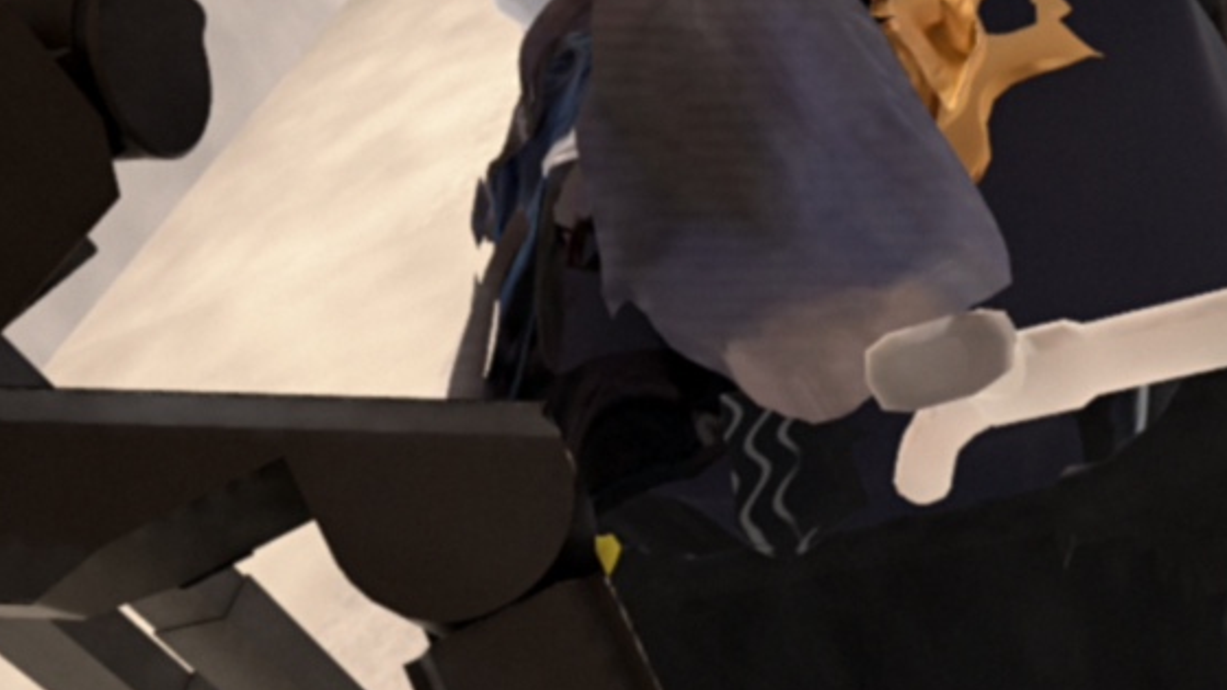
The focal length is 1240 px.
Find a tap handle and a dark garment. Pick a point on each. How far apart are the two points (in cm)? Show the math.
Tap handle: pixel (949, 369), depth ≈ 26.0 cm
Dark garment: pixel (741, 268), depth ≈ 57.4 cm
Gap in the image plane ≈ 9.4 cm
Depth gap = 57.4 − 26.0 = 31.4 cm
Total distance = √(gap in the image plane² + depth gap²) = √(9.4² + 31.4²) = 32.8 cm
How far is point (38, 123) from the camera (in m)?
0.70
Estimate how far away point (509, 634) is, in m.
0.47
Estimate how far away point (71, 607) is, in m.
0.52
